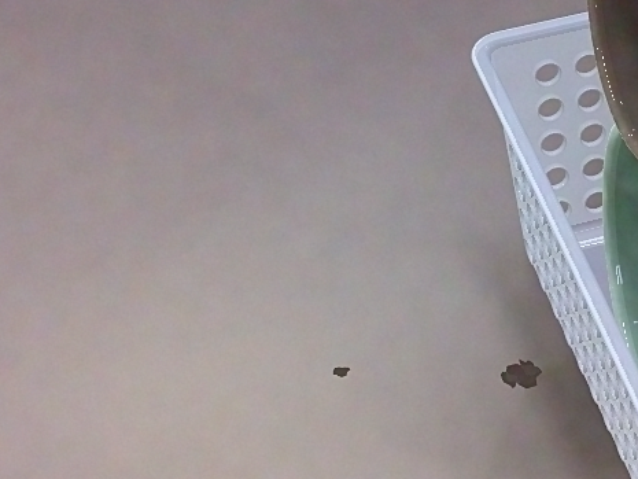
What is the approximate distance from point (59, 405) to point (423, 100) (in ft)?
0.54

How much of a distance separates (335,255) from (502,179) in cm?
5.9

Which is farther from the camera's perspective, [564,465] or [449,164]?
[449,164]

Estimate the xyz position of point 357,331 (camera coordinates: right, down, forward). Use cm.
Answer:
(1.1, 2.7, 111.2)

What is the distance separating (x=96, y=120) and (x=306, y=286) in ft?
0.34

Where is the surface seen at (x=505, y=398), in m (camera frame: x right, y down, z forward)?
(0.053, 0.045, 1.087)

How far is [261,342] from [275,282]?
0.083ft

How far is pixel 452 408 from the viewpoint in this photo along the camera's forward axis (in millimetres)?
1086

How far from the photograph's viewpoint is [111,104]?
1.20m

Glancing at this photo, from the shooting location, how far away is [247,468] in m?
1.07

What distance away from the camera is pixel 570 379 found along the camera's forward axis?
3.577 ft

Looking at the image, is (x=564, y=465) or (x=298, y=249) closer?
(x=564, y=465)

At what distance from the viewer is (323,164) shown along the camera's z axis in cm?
116.7

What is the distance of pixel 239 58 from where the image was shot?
1.21 m

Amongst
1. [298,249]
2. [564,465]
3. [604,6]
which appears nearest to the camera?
[604,6]

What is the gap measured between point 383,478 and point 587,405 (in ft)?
0.21

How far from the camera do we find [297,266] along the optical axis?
1.13m

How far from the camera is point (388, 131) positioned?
1175mm

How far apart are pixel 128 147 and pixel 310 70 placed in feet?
0.21

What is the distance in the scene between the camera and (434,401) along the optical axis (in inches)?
42.85

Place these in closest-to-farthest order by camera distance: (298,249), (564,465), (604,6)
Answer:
(604,6) < (564,465) < (298,249)

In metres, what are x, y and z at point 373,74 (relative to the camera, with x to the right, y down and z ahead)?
(0.017, -0.051, 1.195)

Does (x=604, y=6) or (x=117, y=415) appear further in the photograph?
(x=117, y=415)
